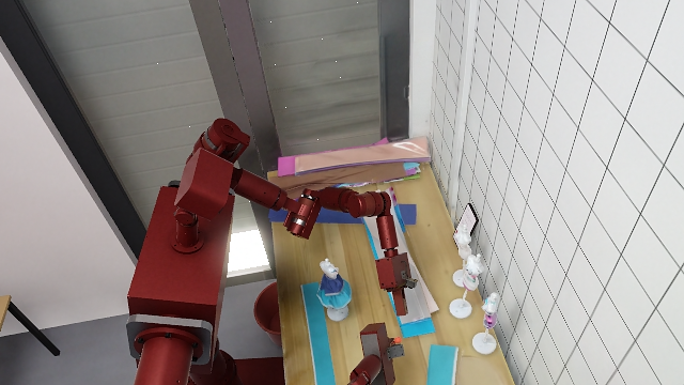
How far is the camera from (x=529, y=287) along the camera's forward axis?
4.209 feet

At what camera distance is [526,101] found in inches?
44.12

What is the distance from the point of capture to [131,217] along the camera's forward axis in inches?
85.29

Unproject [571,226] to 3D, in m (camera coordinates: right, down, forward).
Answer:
(0.435, 0.064, 1.021)

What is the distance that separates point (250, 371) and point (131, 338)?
3.579 ft

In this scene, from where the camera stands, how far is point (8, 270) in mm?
2208

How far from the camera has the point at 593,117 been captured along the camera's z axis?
2.861ft

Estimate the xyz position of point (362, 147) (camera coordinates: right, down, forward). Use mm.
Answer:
(79, -172, 2036)

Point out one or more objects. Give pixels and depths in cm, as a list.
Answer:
- long turquoise strip (317, 316): 158.9 cm
- flat magenta rectangle (283, 162): 203.8 cm
- white dress form (338, 302): 147.2 cm

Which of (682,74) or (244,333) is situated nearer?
(682,74)

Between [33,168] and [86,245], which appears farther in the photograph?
[86,245]

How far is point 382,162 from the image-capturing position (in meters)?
1.968

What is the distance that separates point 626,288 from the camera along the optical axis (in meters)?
0.866

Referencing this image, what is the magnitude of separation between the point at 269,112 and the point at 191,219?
96.4cm

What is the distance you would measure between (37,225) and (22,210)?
9.0 cm

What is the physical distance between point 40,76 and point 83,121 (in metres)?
0.201

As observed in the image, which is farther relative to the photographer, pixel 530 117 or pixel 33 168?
pixel 33 168

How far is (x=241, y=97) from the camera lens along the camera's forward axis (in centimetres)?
184.1
